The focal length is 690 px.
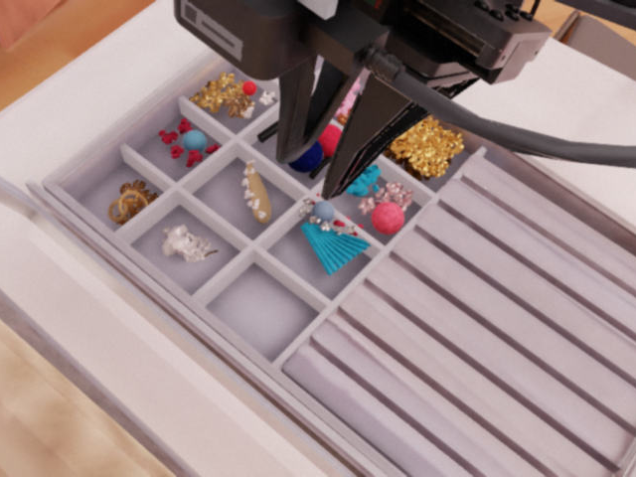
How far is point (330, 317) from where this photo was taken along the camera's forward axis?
0.35 m

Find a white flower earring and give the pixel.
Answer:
(178, 238)

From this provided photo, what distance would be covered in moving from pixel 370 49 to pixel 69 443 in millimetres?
135

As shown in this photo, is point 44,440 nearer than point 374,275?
Yes

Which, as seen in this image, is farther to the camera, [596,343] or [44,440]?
[596,343]

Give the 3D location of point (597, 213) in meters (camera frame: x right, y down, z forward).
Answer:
(0.155, -0.014, 0.379)

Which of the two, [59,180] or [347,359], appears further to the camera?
[59,180]

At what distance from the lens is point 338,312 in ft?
1.16

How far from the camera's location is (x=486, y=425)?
328mm

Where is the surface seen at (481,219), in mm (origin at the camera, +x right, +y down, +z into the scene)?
(90, -11, 377)

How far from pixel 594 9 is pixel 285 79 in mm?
310

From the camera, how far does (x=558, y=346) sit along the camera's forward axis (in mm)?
344

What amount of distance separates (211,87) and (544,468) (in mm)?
281

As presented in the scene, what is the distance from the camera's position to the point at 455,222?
376 millimetres

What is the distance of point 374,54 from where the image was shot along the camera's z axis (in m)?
0.19

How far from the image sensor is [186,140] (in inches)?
15.50

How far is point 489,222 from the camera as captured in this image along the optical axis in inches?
14.83

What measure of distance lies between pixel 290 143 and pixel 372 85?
0.193ft
